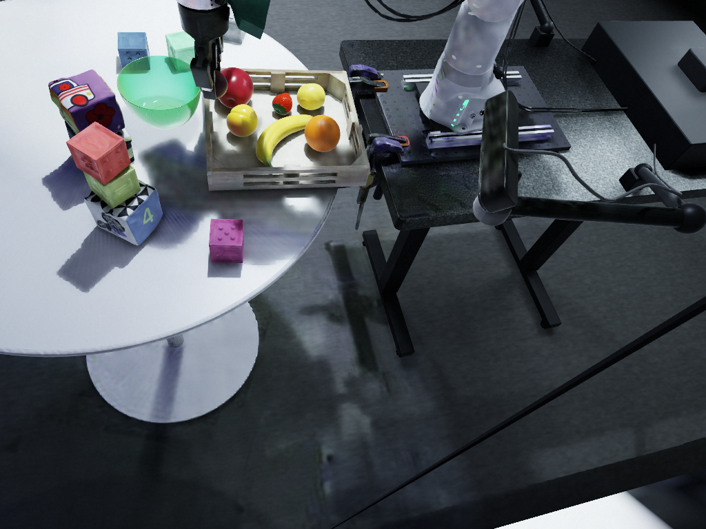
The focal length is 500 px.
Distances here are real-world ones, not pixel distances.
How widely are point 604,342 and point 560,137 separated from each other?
4.115 ft

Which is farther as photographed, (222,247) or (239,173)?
(239,173)

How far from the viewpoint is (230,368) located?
183.8 cm

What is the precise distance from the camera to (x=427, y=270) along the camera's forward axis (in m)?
2.22

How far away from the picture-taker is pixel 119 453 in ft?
5.39

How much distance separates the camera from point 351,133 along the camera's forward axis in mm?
1049

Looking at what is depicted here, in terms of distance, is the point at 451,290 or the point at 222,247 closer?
the point at 222,247

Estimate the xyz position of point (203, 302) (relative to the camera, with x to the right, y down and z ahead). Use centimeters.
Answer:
(-24.4, 6.1, 82.0)

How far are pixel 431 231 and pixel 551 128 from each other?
1086 mm

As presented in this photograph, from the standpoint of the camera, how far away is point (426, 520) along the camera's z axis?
1692mm

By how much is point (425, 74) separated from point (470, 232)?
117.7 centimetres

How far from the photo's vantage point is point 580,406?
2003 mm

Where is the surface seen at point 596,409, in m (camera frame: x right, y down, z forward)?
(0.970, 0.578, 2.008)

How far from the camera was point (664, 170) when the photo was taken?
1.29m

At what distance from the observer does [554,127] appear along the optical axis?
1288mm

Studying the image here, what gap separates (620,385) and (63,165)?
211.6cm

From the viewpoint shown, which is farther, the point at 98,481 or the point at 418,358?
the point at 418,358
